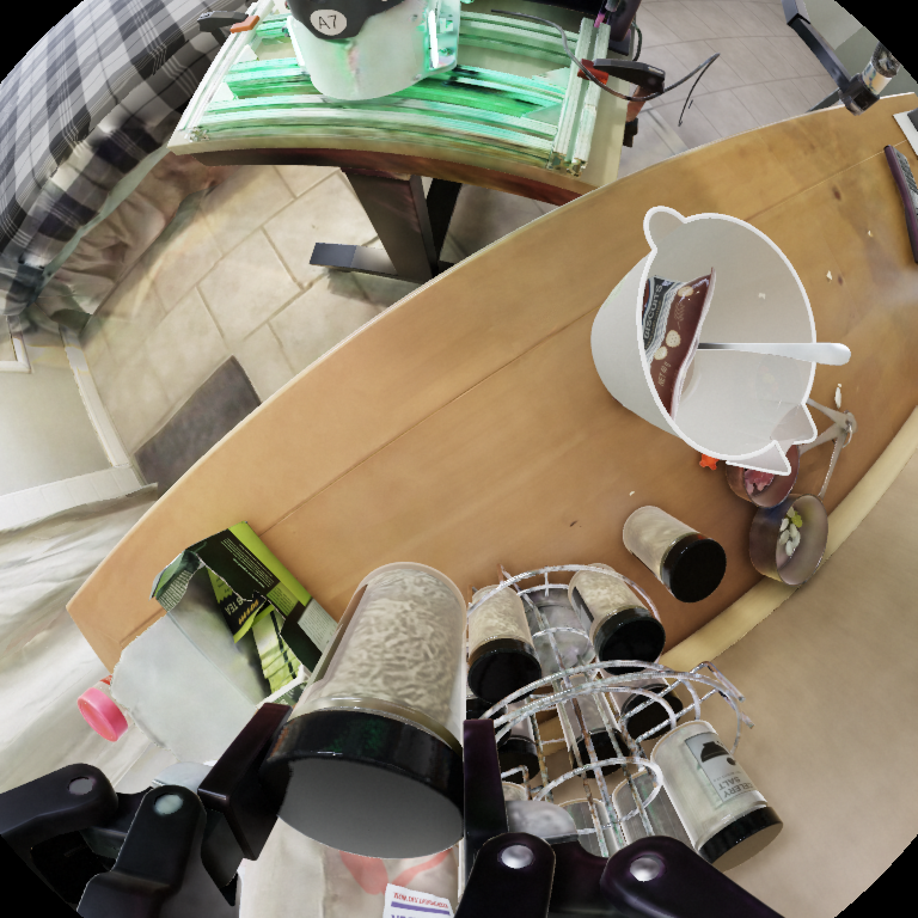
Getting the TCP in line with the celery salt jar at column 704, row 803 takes 14.0 centimeters right and 9.7 centimeters down.
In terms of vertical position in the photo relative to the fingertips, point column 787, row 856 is further down.
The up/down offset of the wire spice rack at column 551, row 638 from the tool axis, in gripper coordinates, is 5.7 centimeters down.
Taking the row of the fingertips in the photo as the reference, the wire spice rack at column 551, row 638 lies above it.
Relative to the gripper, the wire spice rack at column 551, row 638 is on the right.
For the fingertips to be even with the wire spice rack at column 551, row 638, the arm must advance 18.5 centimeters.
